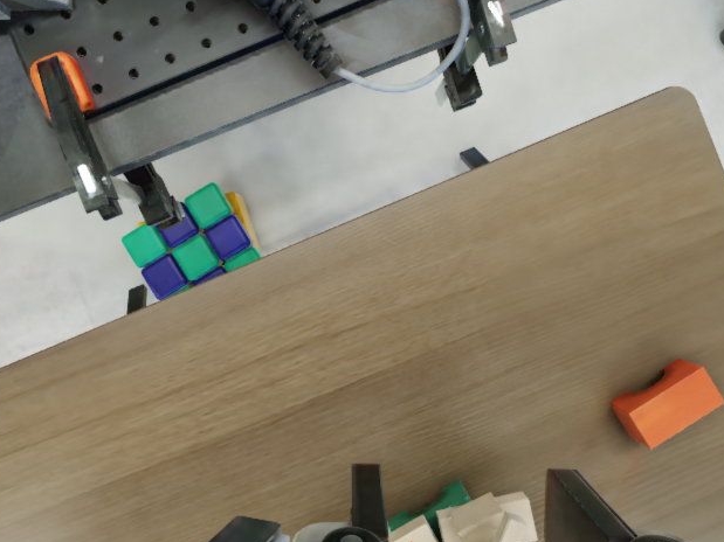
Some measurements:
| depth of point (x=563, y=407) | 43.8cm |
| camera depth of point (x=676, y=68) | 113.3cm |
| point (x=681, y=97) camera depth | 43.3cm |
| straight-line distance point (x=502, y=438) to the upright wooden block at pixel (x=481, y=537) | 9.9cm |
